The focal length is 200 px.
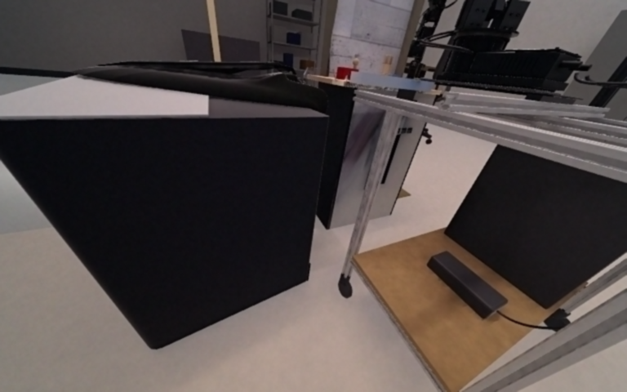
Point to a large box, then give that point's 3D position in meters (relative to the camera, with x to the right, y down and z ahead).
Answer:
(157,225), at (-0.237, 0.045, 0.303)

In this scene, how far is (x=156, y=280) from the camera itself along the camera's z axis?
1.146 feet

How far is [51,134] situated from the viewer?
202 mm

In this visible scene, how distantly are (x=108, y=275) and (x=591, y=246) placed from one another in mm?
818

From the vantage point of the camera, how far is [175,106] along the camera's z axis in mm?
285

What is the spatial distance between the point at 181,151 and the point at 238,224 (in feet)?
0.53

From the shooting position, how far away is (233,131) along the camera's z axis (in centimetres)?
29.0

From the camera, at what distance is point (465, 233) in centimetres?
55.0

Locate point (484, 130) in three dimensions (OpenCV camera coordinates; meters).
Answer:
(0.191, -0.073, 0.222)

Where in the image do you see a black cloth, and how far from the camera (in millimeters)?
(269, 86), 408 millimeters

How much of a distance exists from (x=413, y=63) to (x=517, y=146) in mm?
624

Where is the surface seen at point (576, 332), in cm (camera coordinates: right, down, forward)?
(23.3, 12.1, 17.6)

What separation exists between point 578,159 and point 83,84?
68.3 cm

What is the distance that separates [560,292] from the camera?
40.1 centimetres

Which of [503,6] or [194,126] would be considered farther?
[503,6]

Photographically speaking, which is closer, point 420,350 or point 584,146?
point 584,146

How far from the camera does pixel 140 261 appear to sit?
0.32 meters

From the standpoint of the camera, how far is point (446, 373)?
1.036 feet

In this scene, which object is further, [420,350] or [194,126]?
[420,350]
